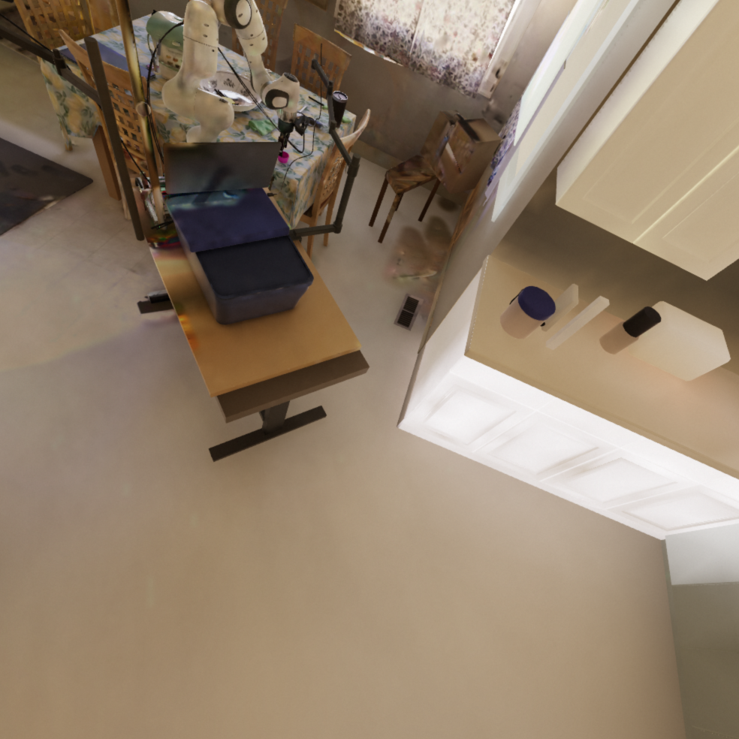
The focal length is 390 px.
Farther one, the tub at (250, 284) or the chair at (316, 208)? Tell me briefly.
The chair, I'd say.
I'm trying to tell which is farther from the camera, the spot at (98, 172) or the spot at (236, 404). Tell me briefly.
The spot at (98, 172), by depth.
Please tell me the depth of the dark rectangular panel at (230, 178) as seen from the camera. Answer in metres. Answer in a sentence.
The depth is 1.44m.
Is it the spot at (169, 62) or the spot at (203, 274) that's closer to the camera? Answer in a sentence.
I'd say the spot at (203, 274).
Please tell me whether the spot at (155, 25) or the spot at (215, 112) is farther from the camera. Answer in a sentence.
That's the spot at (155, 25).
Let me check the distance from the tub at (250, 284) to the chair at (316, 208). Answer in metres. Answer in a sentence.
I get 1.19m.
Can you measure the spot at (215, 112) to the dark rectangular panel at (230, 178) in metres? Answer in a sentence.
I'd say 0.27m.
